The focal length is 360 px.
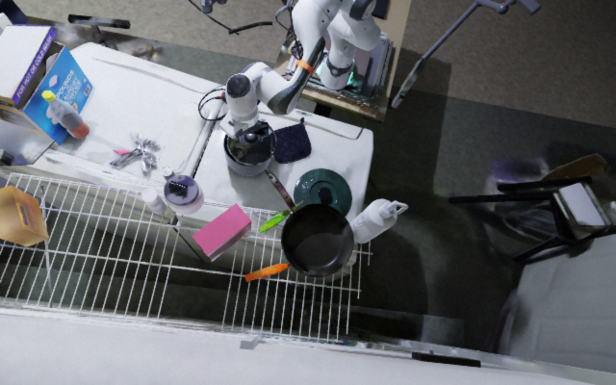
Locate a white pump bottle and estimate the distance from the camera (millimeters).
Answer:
(368, 223), 933 millimeters

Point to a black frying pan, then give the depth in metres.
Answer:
[316, 254], 1.062 metres

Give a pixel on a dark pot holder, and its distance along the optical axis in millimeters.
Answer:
(289, 149), 1488 millimeters

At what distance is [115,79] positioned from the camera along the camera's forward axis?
1.483m

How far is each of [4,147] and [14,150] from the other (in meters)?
0.030

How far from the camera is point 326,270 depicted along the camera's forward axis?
3.382 feet

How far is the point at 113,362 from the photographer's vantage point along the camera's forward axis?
299 millimetres

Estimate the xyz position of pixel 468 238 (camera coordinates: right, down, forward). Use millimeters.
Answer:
(1135, 324, 2527)

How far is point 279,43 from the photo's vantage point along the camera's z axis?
2833 mm

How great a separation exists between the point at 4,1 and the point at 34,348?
8.715 ft

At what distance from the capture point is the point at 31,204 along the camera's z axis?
944mm

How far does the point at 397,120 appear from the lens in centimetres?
276.1

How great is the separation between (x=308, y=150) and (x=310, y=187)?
169 millimetres

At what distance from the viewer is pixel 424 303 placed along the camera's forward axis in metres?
2.329

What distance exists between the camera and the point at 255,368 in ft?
1.188

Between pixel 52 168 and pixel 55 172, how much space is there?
0.071ft

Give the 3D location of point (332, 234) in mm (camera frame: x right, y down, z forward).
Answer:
(75, 127, 1085)

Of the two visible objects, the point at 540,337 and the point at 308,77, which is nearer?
the point at 308,77

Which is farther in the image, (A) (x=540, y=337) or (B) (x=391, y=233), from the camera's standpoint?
(B) (x=391, y=233)

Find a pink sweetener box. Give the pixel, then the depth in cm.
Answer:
[227,222], 92.2 cm

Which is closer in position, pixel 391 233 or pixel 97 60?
pixel 97 60
